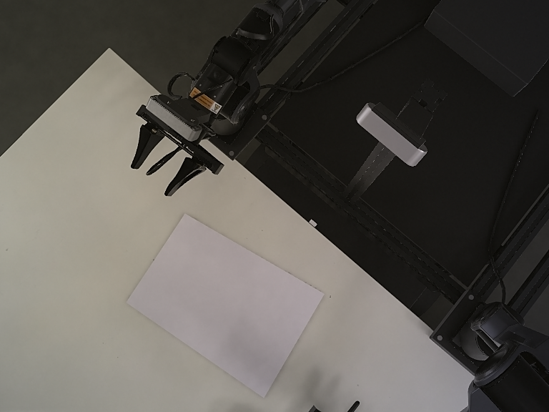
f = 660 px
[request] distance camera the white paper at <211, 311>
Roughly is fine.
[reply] Roughly 1.2 m from the viewpoint.
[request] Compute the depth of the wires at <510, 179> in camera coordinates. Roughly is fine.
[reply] The camera is 1.3 m from the wires at <510, 179>.
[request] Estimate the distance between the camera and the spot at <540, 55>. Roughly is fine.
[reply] The spot at <540, 55> sits about 1.3 m away.
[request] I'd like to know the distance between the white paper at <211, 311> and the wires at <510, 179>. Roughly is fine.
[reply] Best guess: 0.6 m.
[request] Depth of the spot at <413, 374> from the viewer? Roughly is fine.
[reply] Estimated at 1.2 m.
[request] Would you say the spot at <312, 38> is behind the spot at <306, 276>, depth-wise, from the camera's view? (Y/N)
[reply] Y
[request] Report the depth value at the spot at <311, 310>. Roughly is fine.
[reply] Approximately 1.2 m.
